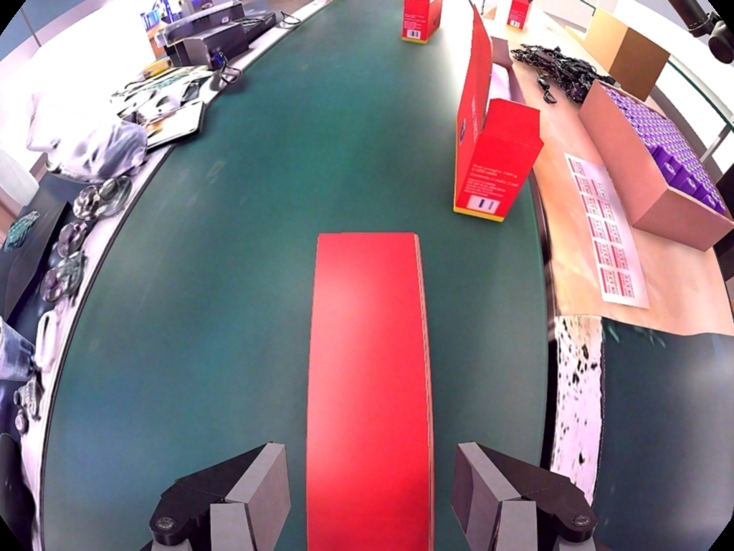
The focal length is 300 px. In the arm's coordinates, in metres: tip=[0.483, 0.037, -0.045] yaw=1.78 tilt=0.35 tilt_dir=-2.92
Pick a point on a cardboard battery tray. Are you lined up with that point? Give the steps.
Cardboard battery tray: at (641, 183)
Going straight down, the gripper lands at: (371, 471)
Error right in the picture ≈ 0.288 m
Error up in the picture ≈ 0.205 m
Picture right, in the arm's axes = (cos(yaw), sin(yaw)) = (cos(1.78), sin(1.78)) = (-0.208, 0.978)
Picture up, in the arm's axes = (-sin(yaw), cos(yaw)) = (-0.978, -0.208)
Move = error right × picture right + error up × picture up = 0.288 × (-0.208, 0.978) + 0.205 × (-0.978, -0.208) = (-0.260, 0.239) m
Goal = tip + move = (0.483, 0.037) + (-0.260, 0.239) = (0.223, 0.276) m
Distance to move = √((-0.260)² + 0.239²) = 0.353 m
Lined up (within 0.02 m)? 0.353 ≥ 0.02, so no
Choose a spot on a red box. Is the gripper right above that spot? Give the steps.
Red box: at (373, 277)
Going straight down, the gripper lands at: (371, 471)
Error right in the picture ≈ 0.001 m
Error up in the picture ≈ 0.076 m
Picture right, in the arm's axes = (cos(yaw), sin(yaw)) = (cos(1.78), sin(1.78)) = (-0.208, 0.978)
Picture up, in the arm's axes = (-sin(yaw), cos(yaw)) = (-0.978, -0.208)
Move = error right × picture right + error up × picture up = 0.001 × (-0.208, 0.978) + 0.076 × (-0.978, -0.208) = (-0.075, -0.015) m
Goal = tip + move = (0.483, 0.037) + (-0.075, -0.015) = (0.408, 0.022) m
Distance to move = √((-0.075)² + (-0.015)²) = 0.076 m
Lined up (within 0.02 m)? 0.076 ≥ 0.02, so no
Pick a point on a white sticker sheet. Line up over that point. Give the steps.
White sticker sheet: at (616, 272)
Going straight down, the gripper lands at: (371, 471)
Error right in the picture ≈ 0.222 m
Error up in the picture ≈ 0.117 m
Picture right, in the arm's axes = (cos(yaw), sin(yaw)) = (cos(1.78), sin(1.78)) = (-0.208, 0.978)
Picture up, in the arm's axes = (-sin(yaw), cos(yaw)) = (-0.978, -0.208)
Move = error right × picture right + error up × picture up = 0.222 × (-0.208, 0.978) + 0.117 × (-0.978, -0.208) = (-0.161, 0.193) m
Goal = tip + move = (0.483, 0.037) + (-0.161, 0.193) = (0.322, 0.230) m
Distance to move = √((-0.161)² + 0.193²) = 0.251 m
Lined up before the move (within 0.02 m)? 0.251 ≥ 0.02, so no
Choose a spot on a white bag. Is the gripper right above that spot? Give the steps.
White bag: at (86, 153)
Going straight down, the gripper lands at: (371, 471)
Error right in the picture ≈ -0.334 m
Error up in the picture ≈ 0.254 m
Picture right, in the arm's axes = (cos(yaw), sin(yaw)) = (cos(1.78), sin(1.78)) = (-0.208, 0.978)
Picture up, in the arm's axes = (-sin(yaw), cos(yaw)) = (-0.978, -0.208)
Move = error right × picture right + error up × picture up = -0.334 × (-0.208, 0.978) + 0.254 × (-0.978, -0.208) = (-0.179, -0.379) m
Goal = tip + move = (0.483, 0.037) + (-0.179, -0.379) = (0.304, -0.342) m
Distance to move = √((-0.179)² + (-0.379)²) = 0.419 m
Lined up (within 0.02 m)? 0.419 ≥ 0.02, so no
